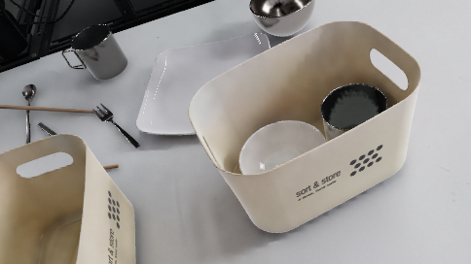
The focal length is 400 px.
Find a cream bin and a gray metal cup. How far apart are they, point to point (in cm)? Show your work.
Cream bin: at (369, 152), depth ≈ 44.8 cm
Gray metal cup: at (91, 49), depth ≈ 76.0 cm
Difference across the image ≈ 49.3 cm
Depth difference = 76.0 - 44.8 = 31.2 cm
Total distance = √(difference across the image² + depth difference²) = √(49.3² + 31.2²) = 58.3 cm
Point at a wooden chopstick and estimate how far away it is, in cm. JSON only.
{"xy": [30, 109], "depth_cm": 79.7}
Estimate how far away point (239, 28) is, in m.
0.812
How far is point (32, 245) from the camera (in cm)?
58.2
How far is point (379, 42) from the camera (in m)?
0.483
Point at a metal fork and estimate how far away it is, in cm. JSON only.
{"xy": [106, 118], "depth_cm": 74.1}
